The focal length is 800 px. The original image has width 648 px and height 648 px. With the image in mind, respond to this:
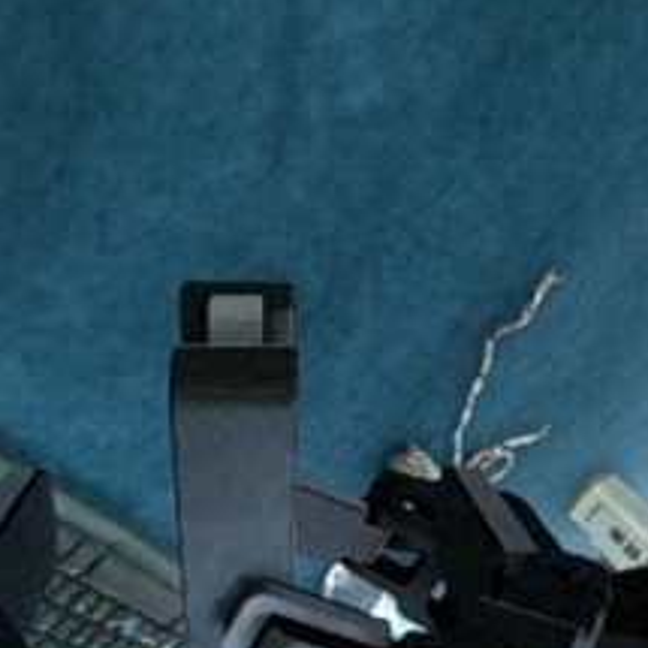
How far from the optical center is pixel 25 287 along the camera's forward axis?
0.32m

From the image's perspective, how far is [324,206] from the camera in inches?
15.31

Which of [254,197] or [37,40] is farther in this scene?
[254,197]

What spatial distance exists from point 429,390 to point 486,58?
238 millimetres

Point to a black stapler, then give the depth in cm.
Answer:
(254,537), 18.1 cm

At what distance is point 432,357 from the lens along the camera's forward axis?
0.54 meters

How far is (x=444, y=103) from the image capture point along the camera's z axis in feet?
1.30

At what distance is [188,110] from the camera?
0.31 metres

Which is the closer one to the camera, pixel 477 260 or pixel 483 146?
pixel 483 146

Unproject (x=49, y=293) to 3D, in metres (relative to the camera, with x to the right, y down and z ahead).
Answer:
(-0.112, -0.012, 0.325)

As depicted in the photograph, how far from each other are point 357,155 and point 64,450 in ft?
0.65

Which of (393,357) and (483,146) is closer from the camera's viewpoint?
(483,146)

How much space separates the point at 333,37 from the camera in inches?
13.16

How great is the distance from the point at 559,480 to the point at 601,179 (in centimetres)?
41.8

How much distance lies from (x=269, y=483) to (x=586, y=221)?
16.62 inches

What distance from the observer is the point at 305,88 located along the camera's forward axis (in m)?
0.34

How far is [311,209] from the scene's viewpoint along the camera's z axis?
385 mm

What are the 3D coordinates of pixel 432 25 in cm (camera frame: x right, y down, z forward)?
(4.6, -12.6, 36.2)
